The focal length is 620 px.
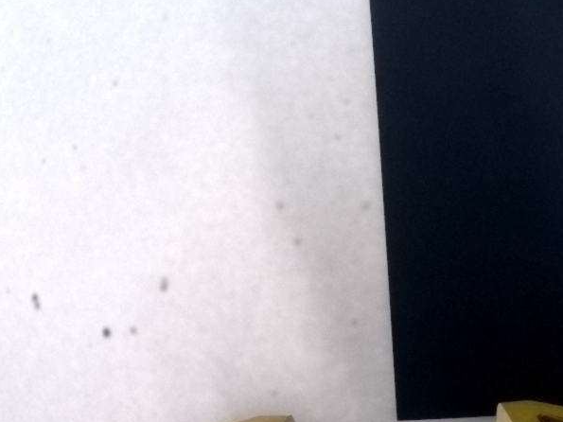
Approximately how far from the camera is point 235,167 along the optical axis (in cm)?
14.1

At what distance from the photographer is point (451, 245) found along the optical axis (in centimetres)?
12.7

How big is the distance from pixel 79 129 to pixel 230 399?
0.077 m

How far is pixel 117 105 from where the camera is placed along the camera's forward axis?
0.150 metres

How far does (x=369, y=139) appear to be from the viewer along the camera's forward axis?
5.32 inches

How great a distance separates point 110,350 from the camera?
142 millimetres

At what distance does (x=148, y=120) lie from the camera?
5.82 inches

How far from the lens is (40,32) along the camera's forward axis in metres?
0.160

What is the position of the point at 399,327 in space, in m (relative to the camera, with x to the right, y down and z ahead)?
(0.025, 0.025, 0.128)

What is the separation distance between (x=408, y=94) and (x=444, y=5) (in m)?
0.024

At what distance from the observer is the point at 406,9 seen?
137mm

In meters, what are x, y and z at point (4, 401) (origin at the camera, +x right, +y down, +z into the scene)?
(-0.075, 0.049, 0.148)

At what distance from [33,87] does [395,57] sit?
3.76 inches

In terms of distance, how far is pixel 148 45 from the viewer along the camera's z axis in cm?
15.1

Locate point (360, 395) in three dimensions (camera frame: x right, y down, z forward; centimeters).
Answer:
(1.7, 4.0, 12.8)
